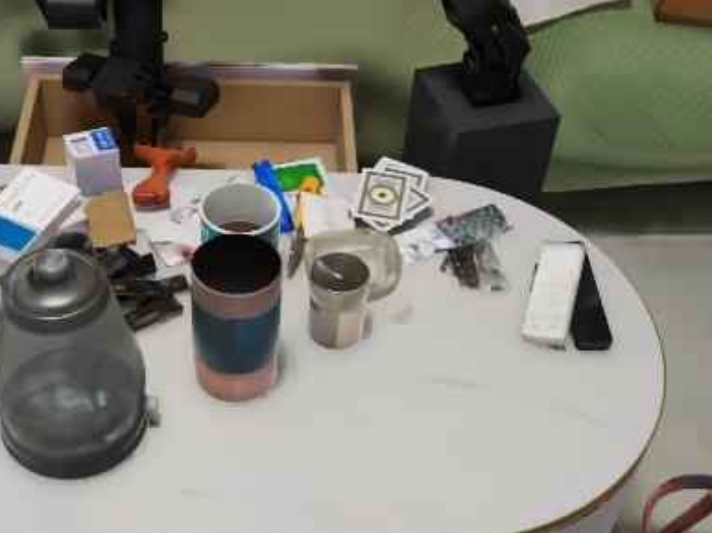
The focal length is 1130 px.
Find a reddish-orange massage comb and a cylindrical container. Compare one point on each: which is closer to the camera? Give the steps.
Reddish-orange massage comb: pixel (170, 159), depth ≈ 128.3 cm
Cylindrical container: pixel (336, 336), depth ≈ 110.4 cm
Compare the depths: 110.4 < 128.3
Closer to the camera: cylindrical container
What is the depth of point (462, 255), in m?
1.213
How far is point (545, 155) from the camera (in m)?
1.447
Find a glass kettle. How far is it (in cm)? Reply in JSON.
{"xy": [78, 375], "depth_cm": 92.1}
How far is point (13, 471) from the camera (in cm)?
100.5
